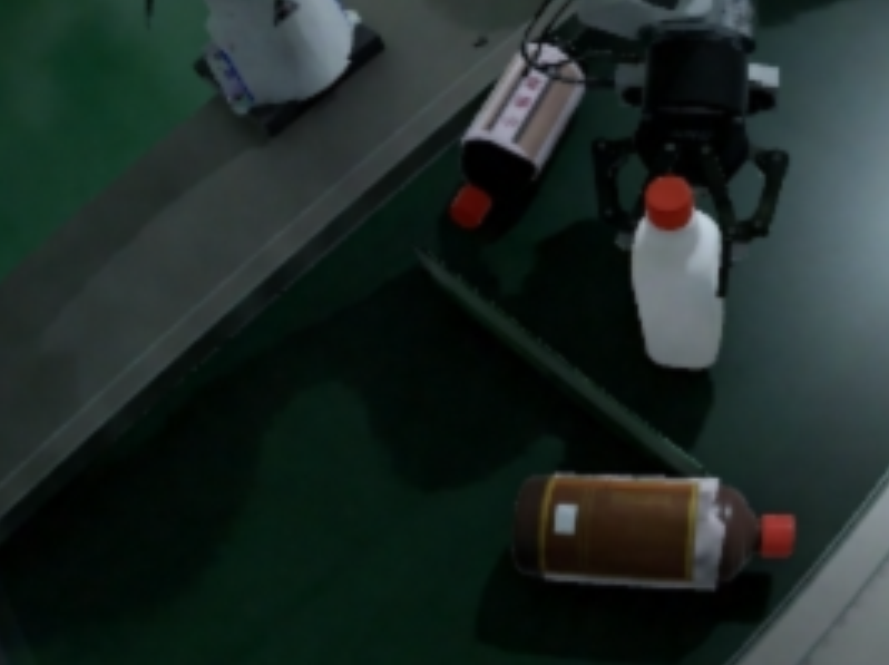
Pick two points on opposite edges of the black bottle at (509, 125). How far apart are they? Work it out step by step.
Physical size ≈ 7.2 cm
Opposite edges: (481, 109), (551, 149)
Size in pixels = √((551 − 481)² + (149 − 109)²) = 81 px
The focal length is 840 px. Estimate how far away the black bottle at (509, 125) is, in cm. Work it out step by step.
Distance from the camera = focal length × physical size / size in pixels = 840 × 7.2 / 81 = 74.7 cm
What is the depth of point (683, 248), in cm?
49.9
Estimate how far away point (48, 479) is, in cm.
71.8
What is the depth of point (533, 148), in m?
0.737
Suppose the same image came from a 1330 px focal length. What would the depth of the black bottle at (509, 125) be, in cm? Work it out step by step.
Distance from the camera = focal length × physical size / size in pixels = 1330 × 7.2 / 81 = 118.2 cm
